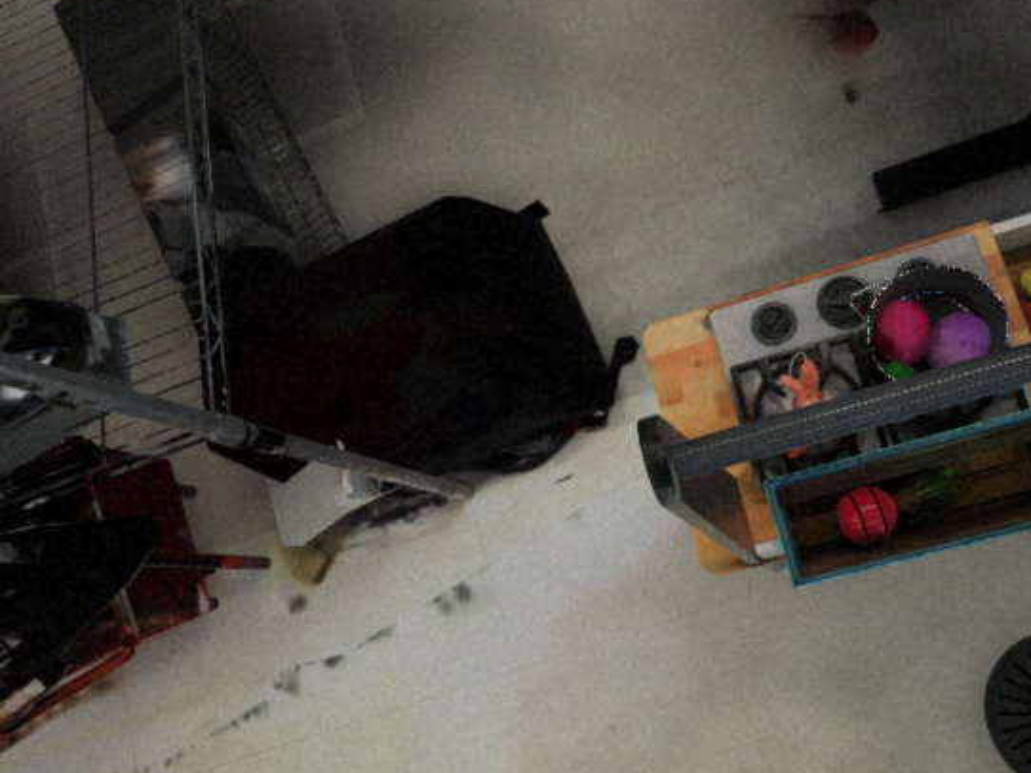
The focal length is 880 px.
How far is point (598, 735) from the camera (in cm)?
152.2
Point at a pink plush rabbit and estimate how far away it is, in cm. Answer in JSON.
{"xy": [805, 395], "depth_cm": 90.6}
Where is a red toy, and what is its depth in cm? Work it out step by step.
Position in the image: (875, 518)
Edge pixels: (839, 522), (952, 492)
Span in the image = √((952 − 839)² + (522 − 492)²) = 117 px
Physical span ≈ 10.2 cm
Depth = focal length × physical span ÷ span in the image = 880 × 10.2 ÷ 117 = 76.7 cm
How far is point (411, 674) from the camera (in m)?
1.619
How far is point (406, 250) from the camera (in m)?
1.319
